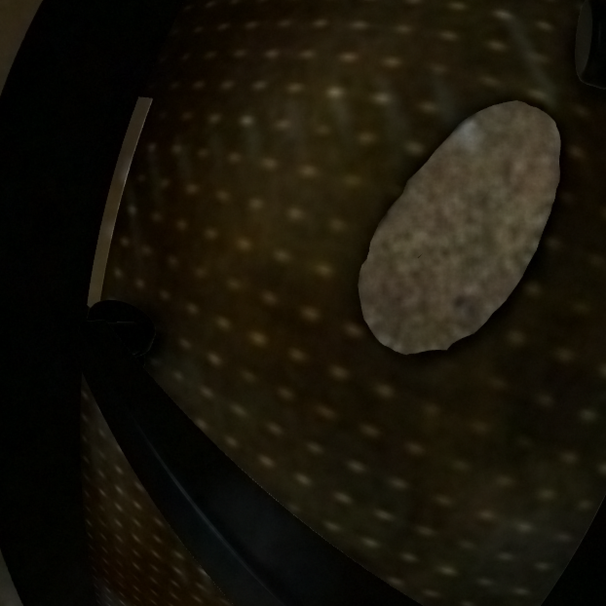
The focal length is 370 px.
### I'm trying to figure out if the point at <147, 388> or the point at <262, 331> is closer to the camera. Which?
the point at <147, 388>

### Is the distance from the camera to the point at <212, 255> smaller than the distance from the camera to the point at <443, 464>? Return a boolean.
false

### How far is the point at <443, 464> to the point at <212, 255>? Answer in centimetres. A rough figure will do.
18 cm

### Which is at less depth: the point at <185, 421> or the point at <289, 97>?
the point at <185, 421>

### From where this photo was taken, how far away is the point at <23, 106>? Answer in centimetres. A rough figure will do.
18 cm

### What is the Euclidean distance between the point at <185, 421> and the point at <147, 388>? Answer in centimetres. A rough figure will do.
3 cm

